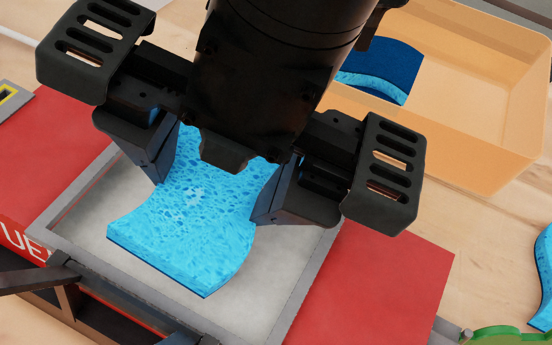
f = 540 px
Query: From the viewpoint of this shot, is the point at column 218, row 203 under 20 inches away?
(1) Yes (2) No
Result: 1
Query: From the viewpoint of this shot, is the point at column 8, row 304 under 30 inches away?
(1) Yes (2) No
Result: 1
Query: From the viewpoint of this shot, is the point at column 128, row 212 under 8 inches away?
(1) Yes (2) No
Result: 2
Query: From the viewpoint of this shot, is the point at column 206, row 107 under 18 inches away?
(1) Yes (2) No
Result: 1
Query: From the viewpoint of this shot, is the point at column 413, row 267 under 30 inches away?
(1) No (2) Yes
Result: 2
